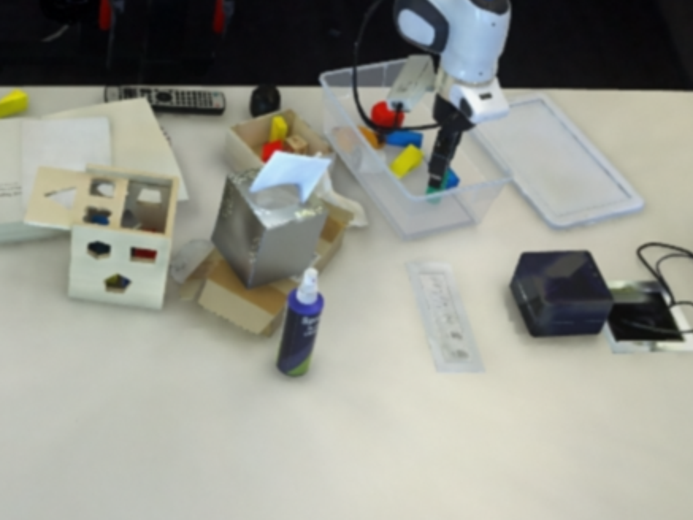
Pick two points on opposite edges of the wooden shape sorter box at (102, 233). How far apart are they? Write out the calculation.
Physical size: about 20.8 cm
Edges: (23, 222), (170, 243)
Size in the image = sqrt((170 - 23)^2 + (243 - 222)^2) = 148 px
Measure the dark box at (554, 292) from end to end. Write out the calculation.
Physical size: about 14.7 cm
Edges: (513, 295), (610, 290)
Size in the image = sqrt((610 - 513)^2 + (295 - 290)^2) = 97 px
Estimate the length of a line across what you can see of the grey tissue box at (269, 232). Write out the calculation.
Physical size: about 15.3 cm
Edges: (217, 214), (315, 249)
Size in the image = sqrt((315 - 217)^2 + (249 - 214)^2) = 104 px
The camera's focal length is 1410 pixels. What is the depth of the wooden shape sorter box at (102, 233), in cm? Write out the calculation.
Distance = focal length * physical size / size in the image = 1410 * 20.8 / 148 = 198.2 cm
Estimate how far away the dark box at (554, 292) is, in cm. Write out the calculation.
Distance = focal length * physical size / size in the image = 1410 * 14.7 / 97 = 213.7 cm
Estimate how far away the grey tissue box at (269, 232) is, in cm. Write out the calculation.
Distance = focal length * physical size / size in the image = 1410 * 15.3 / 104 = 207.4 cm
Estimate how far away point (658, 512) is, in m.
1.935
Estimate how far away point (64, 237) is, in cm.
215.3
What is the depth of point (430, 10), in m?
2.097
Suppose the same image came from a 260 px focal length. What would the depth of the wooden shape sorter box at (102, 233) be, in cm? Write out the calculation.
Distance = focal length * physical size / size in the image = 260 * 20.8 / 148 = 36.5 cm
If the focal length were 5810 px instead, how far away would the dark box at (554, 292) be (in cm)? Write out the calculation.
Distance = focal length * physical size / size in the image = 5810 * 14.7 / 97 = 880.5 cm
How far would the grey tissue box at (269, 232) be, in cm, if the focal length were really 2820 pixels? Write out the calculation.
Distance = focal length * physical size / size in the image = 2820 * 15.3 / 104 = 414.9 cm
